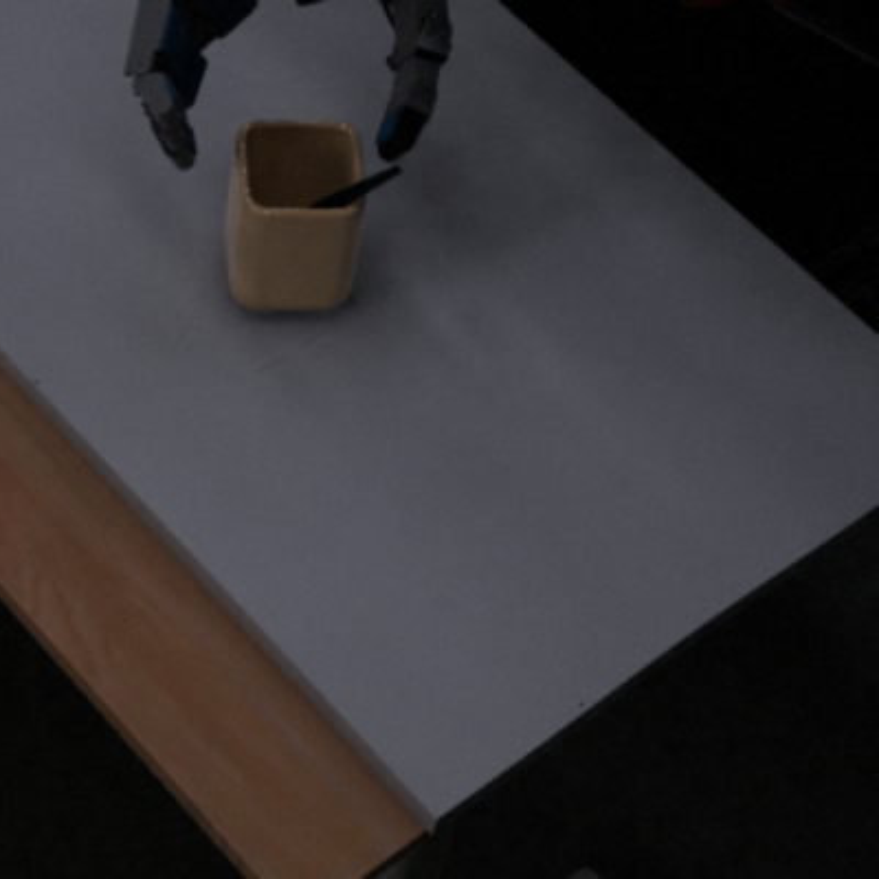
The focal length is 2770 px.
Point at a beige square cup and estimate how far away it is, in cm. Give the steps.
Location: (284, 245)
Edges: (295, 121), (295, 309)
Size in pixels = 309 - 121 = 188 px
Real size ≈ 12.7 cm
Depth = focal length · real size / size in pixels = 2770 · 12.7 / 188 = 187.1 cm
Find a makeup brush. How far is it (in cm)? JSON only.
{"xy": [359, 187], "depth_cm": 177.4}
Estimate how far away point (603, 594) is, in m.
1.763
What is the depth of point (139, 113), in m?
1.973
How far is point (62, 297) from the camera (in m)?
1.875
